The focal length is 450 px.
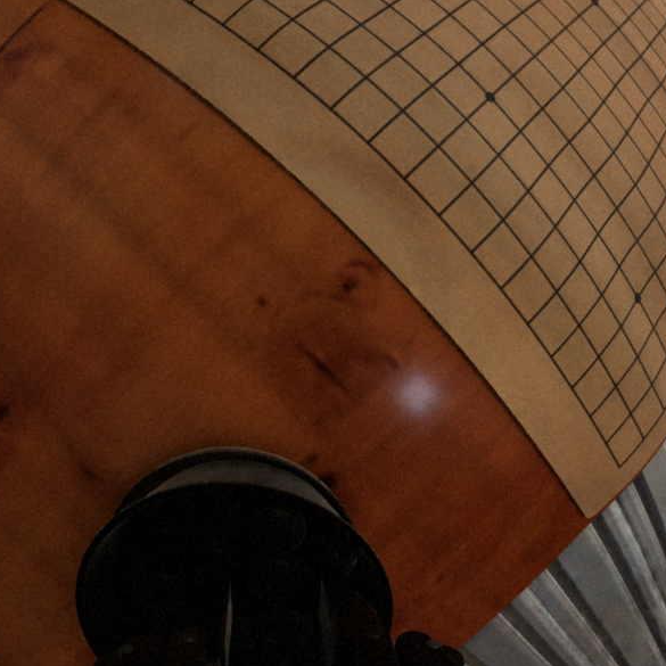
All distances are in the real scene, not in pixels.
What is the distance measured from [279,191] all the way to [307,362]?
0.255 ft

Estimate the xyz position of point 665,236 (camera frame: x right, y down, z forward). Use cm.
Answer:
(20.4, -6.3, 22.3)

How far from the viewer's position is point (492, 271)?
0.675ft

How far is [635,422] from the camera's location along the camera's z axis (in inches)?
8.86

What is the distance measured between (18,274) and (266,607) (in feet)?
0.629

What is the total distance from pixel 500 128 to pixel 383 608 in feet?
0.734

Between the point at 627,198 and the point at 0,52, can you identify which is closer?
the point at 0,52

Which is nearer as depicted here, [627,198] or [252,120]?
[252,120]

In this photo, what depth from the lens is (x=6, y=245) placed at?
6.88 inches

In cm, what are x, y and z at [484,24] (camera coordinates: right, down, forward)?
(8.8, -16.6, 19.8)

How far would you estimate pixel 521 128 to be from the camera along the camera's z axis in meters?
0.206

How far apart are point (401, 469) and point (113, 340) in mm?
149

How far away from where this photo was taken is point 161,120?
0.185m

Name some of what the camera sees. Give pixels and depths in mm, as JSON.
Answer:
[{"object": "go board", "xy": [566, 48], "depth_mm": 209}]

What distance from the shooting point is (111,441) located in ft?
0.618

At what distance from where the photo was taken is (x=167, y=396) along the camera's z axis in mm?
192

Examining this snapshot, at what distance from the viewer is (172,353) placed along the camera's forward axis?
191 millimetres
